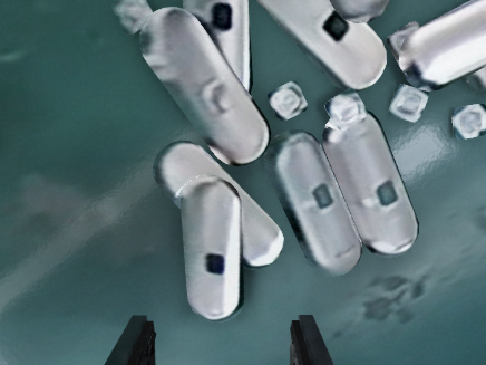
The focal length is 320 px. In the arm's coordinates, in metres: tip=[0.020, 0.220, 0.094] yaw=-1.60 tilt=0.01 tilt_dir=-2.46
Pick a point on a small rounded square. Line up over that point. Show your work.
Small rounded square: at (409, 105)
Where the gripper would land: (225, 309)
Gap right in the image ≈ 0.058 m
Gap up in the image ≈ 0.069 m
Image right, in the arm's axes = (cos(yaw), sin(yaw)) = (cos(-1.60), sin(-1.60)) = (-0.029, -1.000)
Image up, in the arm's axes = (-sin(yaw), cos(yaw)) = (1.000, -0.029)
Move = gap right · image right + gap up · image up = 0.058 · (-0.029, -1.000) + 0.069 · (1.000, -0.029) = (0.067, -0.060) m
Target = tip + move = (0.020, 0.220) + (0.067, -0.060) = (0.087, 0.160) m
Distance to move = √(0.067² + (-0.060)²) = 0.090 m
Lined up already (within 0.02 m)? 0.090 ≥ 0.02, so no
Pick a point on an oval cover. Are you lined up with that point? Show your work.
Oval cover: at (207, 287)
Where the gripper would land: (225, 309)
Gap right in the image ≈ -0.006 m
Gap up in the image ≈ 0.008 m
Image right, in the arm's axes = (cos(yaw), sin(yaw)) = (cos(-1.60), sin(-1.60)) = (-0.029, -1.000)
Image up, in the arm's axes = (-sin(yaw), cos(yaw)) = (1.000, -0.029)
Move = gap right · image right + gap up · image up = -0.006 · (-0.029, -1.000) + 0.008 · (1.000, -0.029) = (0.008, 0.006) m
Target = tip + move = (0.020, 0.220) + (0.008, 0.006) = (0.028, 0.226) m
Distance to move = √(0.008² + 0.006²) = 0.010 m
Lined up (within 0.02 m)? 0.010 < 0.02, so yes
